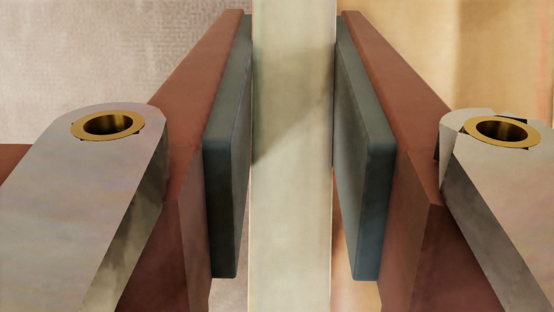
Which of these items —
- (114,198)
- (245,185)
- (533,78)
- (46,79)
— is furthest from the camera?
(46,79)

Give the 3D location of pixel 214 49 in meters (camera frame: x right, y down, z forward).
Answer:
(-0.010, -0.017, 0.076)

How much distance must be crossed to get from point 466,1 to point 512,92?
23mm

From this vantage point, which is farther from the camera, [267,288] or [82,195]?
[267,288]

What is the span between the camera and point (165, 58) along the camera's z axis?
169 millimetres

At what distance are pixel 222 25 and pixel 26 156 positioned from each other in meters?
0.059

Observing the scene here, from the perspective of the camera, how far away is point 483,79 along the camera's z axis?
11.2 centimetres

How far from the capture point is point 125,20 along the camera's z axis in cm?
16.9

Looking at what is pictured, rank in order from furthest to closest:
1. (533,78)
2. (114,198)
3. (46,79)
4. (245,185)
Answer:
(46,79)
(533,78)
(245,185)
(114,198)

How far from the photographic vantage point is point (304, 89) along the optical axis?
0.084 metres

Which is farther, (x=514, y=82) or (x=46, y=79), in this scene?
(x=46, y=79)

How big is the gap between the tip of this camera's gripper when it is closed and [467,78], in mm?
42

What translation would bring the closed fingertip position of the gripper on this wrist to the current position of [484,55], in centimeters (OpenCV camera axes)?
(4.5, -0.3, 0.7)

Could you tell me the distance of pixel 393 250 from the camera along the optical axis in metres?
0.051

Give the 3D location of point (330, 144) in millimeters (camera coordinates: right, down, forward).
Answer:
(9, -2, 84)

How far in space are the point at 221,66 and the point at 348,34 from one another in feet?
0.098

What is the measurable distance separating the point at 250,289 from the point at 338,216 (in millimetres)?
35

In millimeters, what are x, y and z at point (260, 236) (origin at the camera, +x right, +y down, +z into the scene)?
(-3, 14, 85)

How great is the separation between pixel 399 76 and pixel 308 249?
0.114 ft

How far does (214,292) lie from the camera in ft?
0.560

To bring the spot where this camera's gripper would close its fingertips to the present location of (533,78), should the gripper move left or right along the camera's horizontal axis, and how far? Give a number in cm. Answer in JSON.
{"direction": "right", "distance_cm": 5.6}

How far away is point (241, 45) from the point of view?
8.1cm

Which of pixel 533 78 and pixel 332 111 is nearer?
pixel 332 111

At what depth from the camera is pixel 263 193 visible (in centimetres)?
8.4

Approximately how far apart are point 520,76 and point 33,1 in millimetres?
157

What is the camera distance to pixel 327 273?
0.279ft

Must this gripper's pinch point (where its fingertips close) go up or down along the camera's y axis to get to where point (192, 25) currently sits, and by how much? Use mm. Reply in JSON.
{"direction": "up", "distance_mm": 25}
